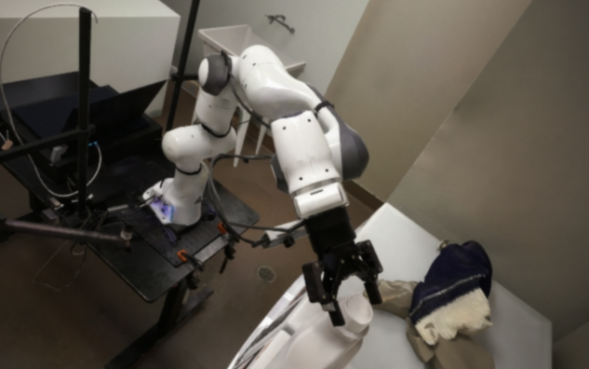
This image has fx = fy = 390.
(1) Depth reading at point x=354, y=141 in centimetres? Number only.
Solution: 70
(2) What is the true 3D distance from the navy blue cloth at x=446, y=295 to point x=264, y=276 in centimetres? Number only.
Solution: 155
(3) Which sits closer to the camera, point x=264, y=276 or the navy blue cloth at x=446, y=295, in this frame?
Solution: navy blue cloth at x=446, y=295
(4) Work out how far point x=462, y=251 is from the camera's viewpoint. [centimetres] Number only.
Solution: 114
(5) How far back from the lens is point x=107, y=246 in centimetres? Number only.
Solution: 130
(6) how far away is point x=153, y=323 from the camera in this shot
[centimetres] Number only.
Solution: 193
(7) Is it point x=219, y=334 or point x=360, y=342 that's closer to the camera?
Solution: point x=360, y=342
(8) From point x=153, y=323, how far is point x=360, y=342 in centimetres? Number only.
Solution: 156
